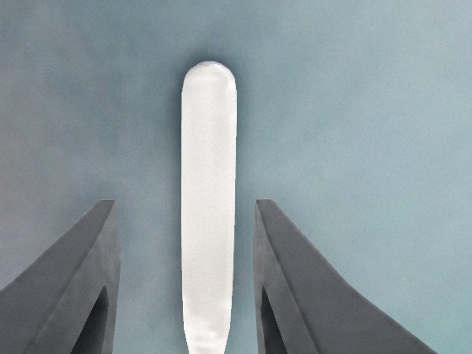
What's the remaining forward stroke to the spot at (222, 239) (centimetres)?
1 cm.
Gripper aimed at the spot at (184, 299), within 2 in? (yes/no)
Yes.
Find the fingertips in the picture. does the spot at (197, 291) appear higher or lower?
Lower.
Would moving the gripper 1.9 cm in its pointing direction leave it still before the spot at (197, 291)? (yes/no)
No.
